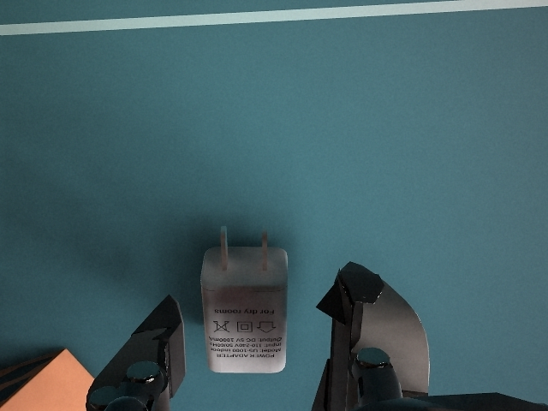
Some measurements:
measured distance the white power adapter located at (259, 313) to the surface at (489, 250): 3.4 in
distance between the surface at (248, 18) and the surface at (372, 213): 3.1 in
depth of the white power adapter located at (259, 313): 7.4 in
estimated depth of the surface at (372, 213): 7.6 in
shallower of the surface at (388, 223) and the surface at (240, 12): the surface at (240, 12)
the surface at (248, 18) z distance from camera: 6.2 in
less depth (the surface at (192, 16) vs the surface at (70, 312)): the surface at (192, 16)
the surface at (388, 223) / the surface at (192, 16) distance: 3.7 in
